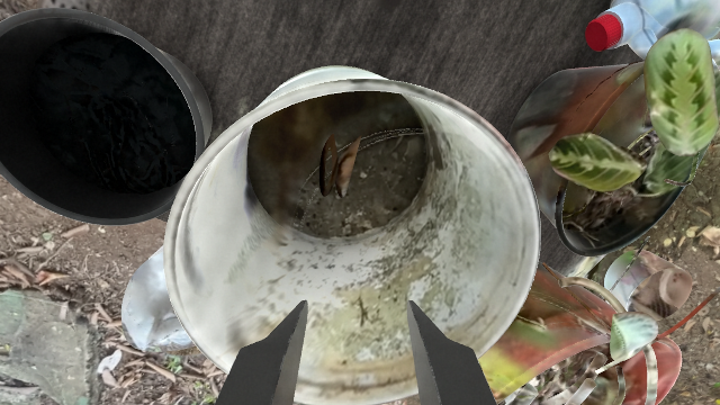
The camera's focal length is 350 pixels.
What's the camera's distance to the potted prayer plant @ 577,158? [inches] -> about 10.7 in
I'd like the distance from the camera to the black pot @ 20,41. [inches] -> about 8.9 in
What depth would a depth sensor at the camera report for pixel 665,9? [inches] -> about 11.4 in
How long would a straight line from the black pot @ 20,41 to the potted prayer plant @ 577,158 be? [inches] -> about 15.5 in
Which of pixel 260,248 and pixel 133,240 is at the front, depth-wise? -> pixel 260,248
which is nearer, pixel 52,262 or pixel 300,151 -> pixel 300,151
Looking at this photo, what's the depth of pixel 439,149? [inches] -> about 12.0 in
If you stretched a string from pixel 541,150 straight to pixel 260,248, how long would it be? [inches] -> about 10.3 in
